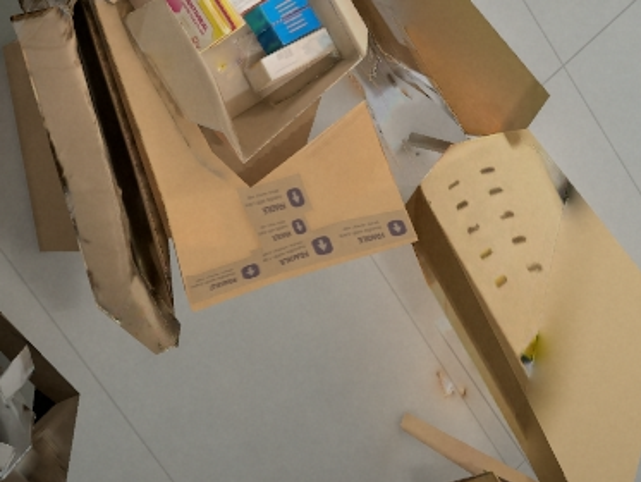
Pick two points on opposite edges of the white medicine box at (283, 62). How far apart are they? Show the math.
True size ≈ 15.4 cm
Opposite edges: (250, 80), (331, 38)
Size in pixels = sqrt((331 - 250)^2 + (80 - 38)^2) = 91 px
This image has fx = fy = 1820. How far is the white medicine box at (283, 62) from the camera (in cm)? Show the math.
Depth = focal length * true size / size in pixels = 1820 * 15.4 / 91 = 308.0 cm
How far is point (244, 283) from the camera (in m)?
2.85
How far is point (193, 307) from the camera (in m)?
2.81
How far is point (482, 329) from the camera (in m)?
3.27
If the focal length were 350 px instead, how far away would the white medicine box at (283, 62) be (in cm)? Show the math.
Depth = focal length * true size / size in pixels = 350 * 15.4 / 91 = 59.2 cm
